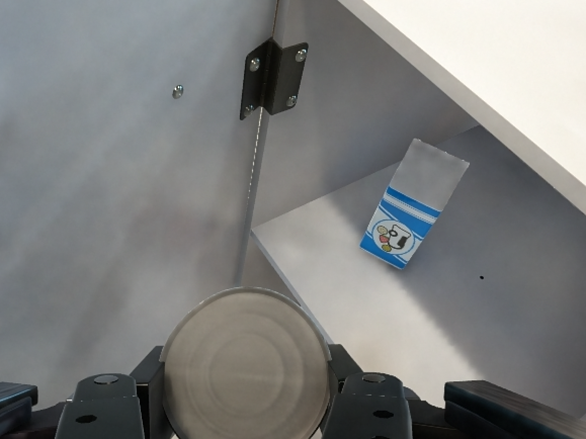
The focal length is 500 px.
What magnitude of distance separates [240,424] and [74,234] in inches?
5.09

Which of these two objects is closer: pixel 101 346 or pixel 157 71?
pixel 157 71

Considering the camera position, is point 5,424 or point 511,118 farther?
point 511,118

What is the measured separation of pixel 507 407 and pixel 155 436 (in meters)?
0.07

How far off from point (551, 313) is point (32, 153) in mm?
380

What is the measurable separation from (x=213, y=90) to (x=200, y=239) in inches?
4.86

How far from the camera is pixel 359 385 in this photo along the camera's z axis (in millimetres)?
97

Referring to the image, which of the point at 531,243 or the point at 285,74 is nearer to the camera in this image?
the point at 285,74

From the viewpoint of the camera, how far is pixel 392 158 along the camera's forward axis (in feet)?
1.49

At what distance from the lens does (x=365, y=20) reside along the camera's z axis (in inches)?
8.21

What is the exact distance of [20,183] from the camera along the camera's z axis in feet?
0.55

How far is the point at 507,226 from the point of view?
44.3cm

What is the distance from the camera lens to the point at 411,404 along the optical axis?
106 mm

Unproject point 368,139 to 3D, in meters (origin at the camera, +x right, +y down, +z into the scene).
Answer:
(0.059, -0.063, 0.400)

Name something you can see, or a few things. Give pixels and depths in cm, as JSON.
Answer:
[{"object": "grey cylinder", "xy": [218, 351], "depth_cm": 12.5}]

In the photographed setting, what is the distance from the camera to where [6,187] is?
0.533ft

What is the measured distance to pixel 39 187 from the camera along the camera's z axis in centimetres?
17.6

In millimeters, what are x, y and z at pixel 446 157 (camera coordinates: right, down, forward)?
(97, -39, 327)
